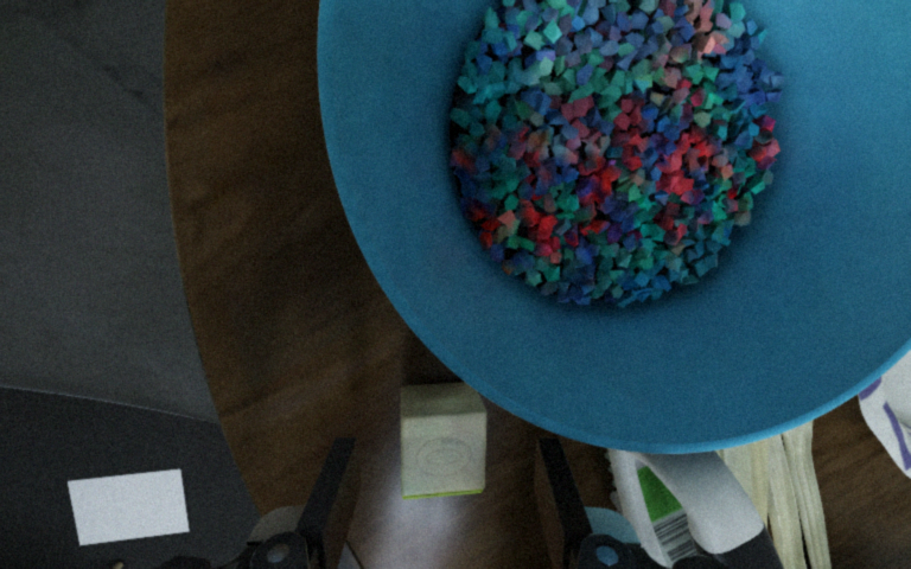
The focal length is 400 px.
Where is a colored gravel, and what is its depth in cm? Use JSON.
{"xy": [667, 152], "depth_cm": 13.7}
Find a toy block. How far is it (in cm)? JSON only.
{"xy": [454, 419], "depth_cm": 13.3}
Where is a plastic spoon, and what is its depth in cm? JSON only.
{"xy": [797, 454], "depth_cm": 18.3}
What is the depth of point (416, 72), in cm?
11.5
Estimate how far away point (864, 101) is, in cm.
12.6
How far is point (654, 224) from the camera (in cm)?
14.1
